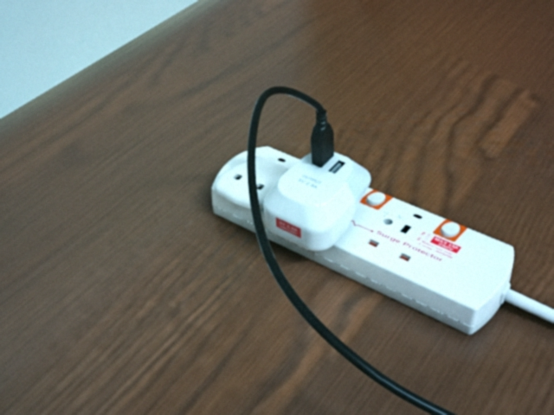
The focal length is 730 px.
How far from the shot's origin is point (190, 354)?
43.6 centimetres

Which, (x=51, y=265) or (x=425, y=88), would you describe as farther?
(x=425, y=88)

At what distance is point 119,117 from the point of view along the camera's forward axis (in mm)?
618

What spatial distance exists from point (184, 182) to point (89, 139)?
0.101 meters

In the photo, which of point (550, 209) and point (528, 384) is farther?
point (550, 209)

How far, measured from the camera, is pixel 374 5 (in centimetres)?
74.5

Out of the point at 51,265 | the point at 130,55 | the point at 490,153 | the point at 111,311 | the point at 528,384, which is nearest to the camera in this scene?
the point at 528,384

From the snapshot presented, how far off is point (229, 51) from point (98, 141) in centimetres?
16.7

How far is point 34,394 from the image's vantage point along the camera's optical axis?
420 mm

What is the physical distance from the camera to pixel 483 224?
508mm

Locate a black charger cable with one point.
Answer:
(281, 278)

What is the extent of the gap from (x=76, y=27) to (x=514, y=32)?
0.406 m

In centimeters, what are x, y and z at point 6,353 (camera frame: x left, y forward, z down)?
(16.3, 44.2, 8.8)

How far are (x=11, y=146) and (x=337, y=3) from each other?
35.7 centimetres

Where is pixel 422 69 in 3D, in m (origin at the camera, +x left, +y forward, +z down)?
(-0.130, 0.654, -0.123)

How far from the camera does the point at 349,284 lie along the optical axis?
0.472 metres

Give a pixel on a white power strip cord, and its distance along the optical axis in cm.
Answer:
(537,309), 43.5 cm

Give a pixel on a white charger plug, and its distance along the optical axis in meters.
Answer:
[299,196], 0.447 meters

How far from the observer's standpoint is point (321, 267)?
484 mm

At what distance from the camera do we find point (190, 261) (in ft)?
1.614
